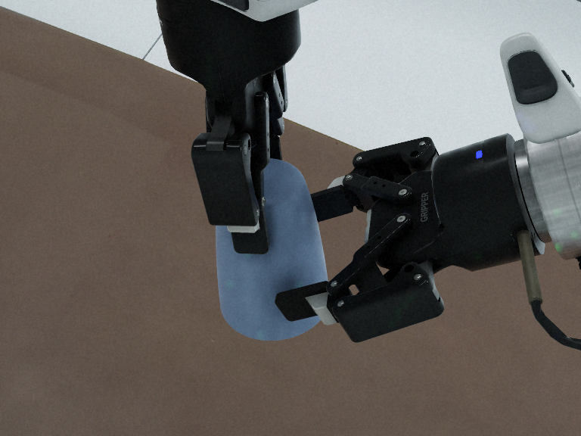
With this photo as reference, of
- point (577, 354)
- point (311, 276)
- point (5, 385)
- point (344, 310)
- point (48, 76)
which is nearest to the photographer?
point (344, 310)

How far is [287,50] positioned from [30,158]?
596 mm

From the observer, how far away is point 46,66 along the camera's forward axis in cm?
107.4

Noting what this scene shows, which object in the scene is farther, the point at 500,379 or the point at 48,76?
the point at 48,76

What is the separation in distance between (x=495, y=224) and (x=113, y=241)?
54.1 cm

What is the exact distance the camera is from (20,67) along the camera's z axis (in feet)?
3.477

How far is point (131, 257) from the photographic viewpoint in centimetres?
89.3

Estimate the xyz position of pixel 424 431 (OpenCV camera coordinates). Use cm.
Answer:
(13.7, 21.8, 83.7)

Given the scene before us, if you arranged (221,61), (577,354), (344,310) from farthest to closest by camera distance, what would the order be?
(577,354) → (344,310) → (221,61)

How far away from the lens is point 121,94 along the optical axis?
42.18 inches

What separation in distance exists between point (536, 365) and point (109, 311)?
48.8cm

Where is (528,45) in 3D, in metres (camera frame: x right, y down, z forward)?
(0.133, -0.096, 0.456)

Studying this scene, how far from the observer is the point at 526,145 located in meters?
0.449

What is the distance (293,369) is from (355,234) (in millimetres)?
233

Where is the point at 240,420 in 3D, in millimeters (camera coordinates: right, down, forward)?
(-48, 195, 788)

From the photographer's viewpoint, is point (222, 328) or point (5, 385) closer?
point (5, 385)

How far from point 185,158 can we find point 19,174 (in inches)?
8.13

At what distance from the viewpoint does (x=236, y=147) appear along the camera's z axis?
1.365 ft

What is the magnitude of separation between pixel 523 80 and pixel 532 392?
1.807 feet

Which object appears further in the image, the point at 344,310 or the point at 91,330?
the point at 91,330

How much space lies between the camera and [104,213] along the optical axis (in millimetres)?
927

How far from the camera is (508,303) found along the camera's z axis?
1006mm

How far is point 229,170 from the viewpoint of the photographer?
0.423m
